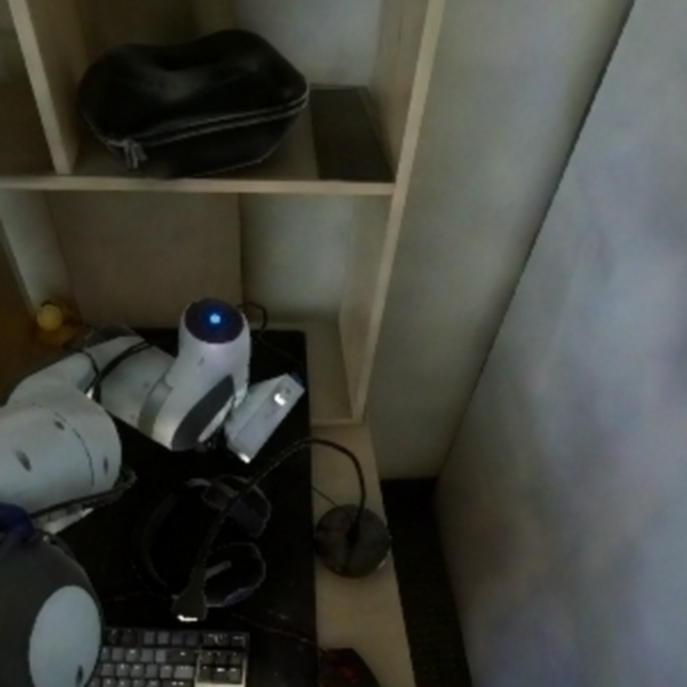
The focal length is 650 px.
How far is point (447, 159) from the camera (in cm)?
108.9
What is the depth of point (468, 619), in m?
1.657
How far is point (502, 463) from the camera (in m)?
1.408
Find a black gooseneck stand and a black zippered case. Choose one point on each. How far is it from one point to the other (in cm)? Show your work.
Black gooseneck stand: at (333, 532), depth ≈ 101.9 cm
Black zippered case: at (163, 99), depth ≈ 67.0 cm
Difference across the image ≈ 53.8 cm
Depth difference = 101.9 - 67.0 = 34.9 cm
Distance = √(difference across the image² + depth difference²) = √(53.8² + 34.9²) = 64.1 cm
